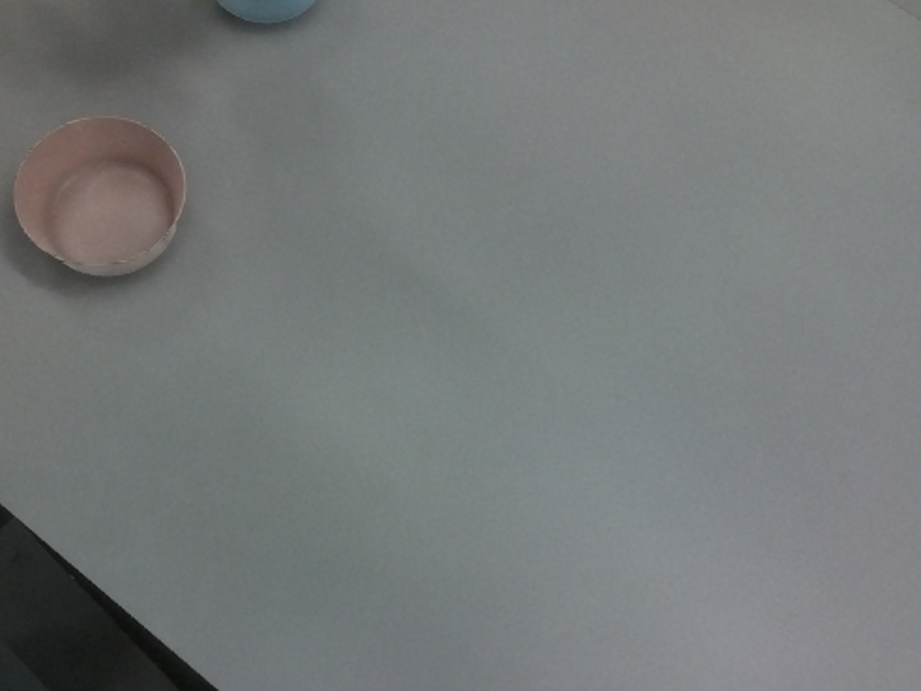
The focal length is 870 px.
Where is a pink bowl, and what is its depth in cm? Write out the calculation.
Pixel: (103, 220)
Edges: (26, 155), (175, 230)
Size in pixels = √((175 - 26)² + (230 - 155)²) = 167 px
Actual size ≈ 12.3 cm
Distance = focal length × actual size / size in pixels = 870 × 12.3 / 167 = 64.1 cm
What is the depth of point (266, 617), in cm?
56.5
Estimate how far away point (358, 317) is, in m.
0.639
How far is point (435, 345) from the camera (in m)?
0.636
